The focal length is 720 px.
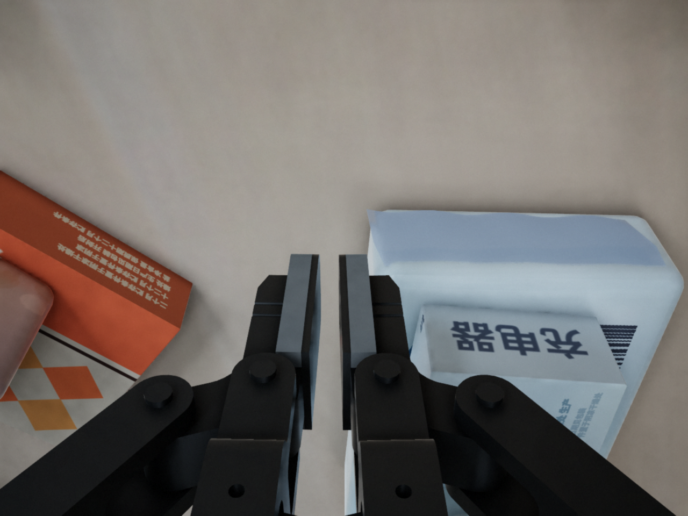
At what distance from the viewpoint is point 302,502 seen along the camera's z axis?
1.203 ft

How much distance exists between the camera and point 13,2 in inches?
8.81

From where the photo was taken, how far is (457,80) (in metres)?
0.239

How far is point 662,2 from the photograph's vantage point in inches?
8.85

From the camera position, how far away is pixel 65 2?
22.4 cm

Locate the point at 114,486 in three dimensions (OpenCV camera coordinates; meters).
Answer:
(-0.037, 0.037, 0.118)

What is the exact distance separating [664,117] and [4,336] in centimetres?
22.8

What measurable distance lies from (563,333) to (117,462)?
0.507ft

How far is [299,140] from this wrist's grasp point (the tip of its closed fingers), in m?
0.095

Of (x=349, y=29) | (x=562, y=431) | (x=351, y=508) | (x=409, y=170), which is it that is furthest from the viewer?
(x=351, y=508)

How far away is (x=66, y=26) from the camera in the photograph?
8.98 inches

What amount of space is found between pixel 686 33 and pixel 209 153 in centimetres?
16.1

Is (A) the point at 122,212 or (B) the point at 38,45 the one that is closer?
(B) the point at 38,45

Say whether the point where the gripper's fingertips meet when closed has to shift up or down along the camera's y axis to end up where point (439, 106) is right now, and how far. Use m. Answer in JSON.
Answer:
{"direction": "up", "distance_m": 0.062}

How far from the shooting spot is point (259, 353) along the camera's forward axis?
0.458ft

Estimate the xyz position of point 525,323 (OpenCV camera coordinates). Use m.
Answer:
(0.058, 0.021, 0.232)

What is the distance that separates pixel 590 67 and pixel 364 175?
8.3 cm

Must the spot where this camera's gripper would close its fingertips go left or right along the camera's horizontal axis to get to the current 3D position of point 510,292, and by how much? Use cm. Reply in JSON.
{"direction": "right", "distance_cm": 5.8}

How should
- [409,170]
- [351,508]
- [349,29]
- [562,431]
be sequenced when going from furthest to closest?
[351,508] → [409,170] → [349,29] → [562,431]

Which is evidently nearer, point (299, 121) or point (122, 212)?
point (299, 121)

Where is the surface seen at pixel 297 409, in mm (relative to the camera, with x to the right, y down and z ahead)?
(-9, 29, 138)

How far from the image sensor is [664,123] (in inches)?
9.77

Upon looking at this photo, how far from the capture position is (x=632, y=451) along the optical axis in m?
0.345

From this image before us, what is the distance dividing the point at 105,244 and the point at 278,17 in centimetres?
10.6

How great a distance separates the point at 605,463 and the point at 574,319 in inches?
4.86

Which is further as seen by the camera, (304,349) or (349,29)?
(349,29)

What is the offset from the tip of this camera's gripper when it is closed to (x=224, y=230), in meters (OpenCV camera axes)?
(-0.041, -0.021, 0.100)
